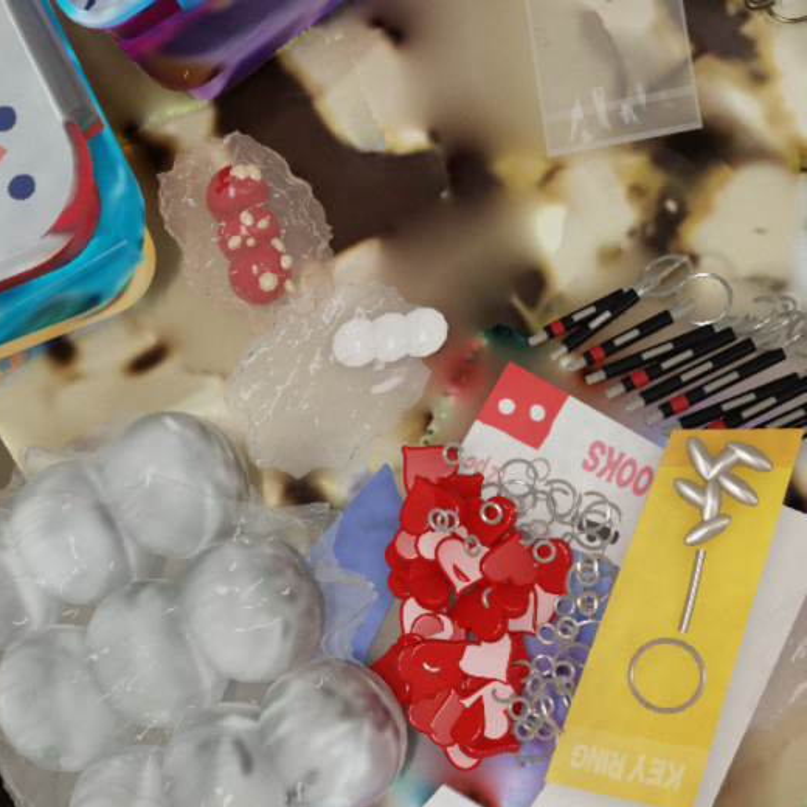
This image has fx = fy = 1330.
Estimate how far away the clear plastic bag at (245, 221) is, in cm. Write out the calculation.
True size ≈ 8.9 cm
Endpoints: (213, 136), (281, 318)
Apparent size = sqrt((281 - 213)^2 + (318 - 136)^2) = 194 px
Depth = focal length * true size / apparent size = 1330 * 8.9 / 194 = 61.0 cm
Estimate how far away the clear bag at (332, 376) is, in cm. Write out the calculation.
True size ≈ 10.0 cm
Endpoints: (247, 444), (422, 307)
Apparent size = sqrt((422 - 247)^2 + (444 - 307)^2) = 222 px
Depth = focal length * true size / apparent size = 1330 * 10.0 / 222 = 59.9 cm
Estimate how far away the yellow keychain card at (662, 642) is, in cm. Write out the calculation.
True size ≈ 16.0 cm
Endpoints: (617, 797), (725, 430)
Apparent size = sqrt((725 - 617)^2 + (797 - 430)^2) = 383 px
Depth = focal length * true size / apparent size = 1330 * 16.0 / 383 = 55.6 cm
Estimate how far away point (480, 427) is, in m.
0.590
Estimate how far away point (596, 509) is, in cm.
57.5
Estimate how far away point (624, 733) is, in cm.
55.6
